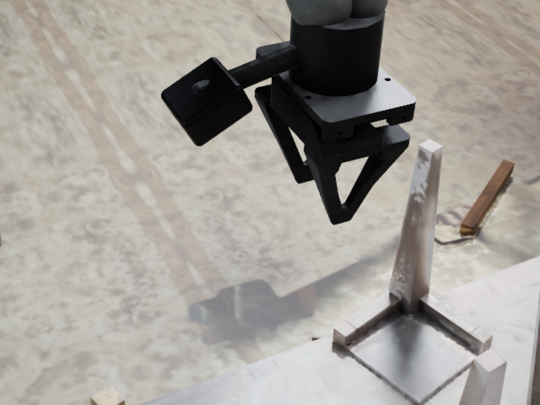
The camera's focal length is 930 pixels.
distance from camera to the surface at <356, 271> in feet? ~7.4 feet
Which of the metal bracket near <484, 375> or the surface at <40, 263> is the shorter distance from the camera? The metal bracket near <484, 375>
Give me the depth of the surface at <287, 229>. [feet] ~7.8 feet
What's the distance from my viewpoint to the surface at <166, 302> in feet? ~7.1 feet
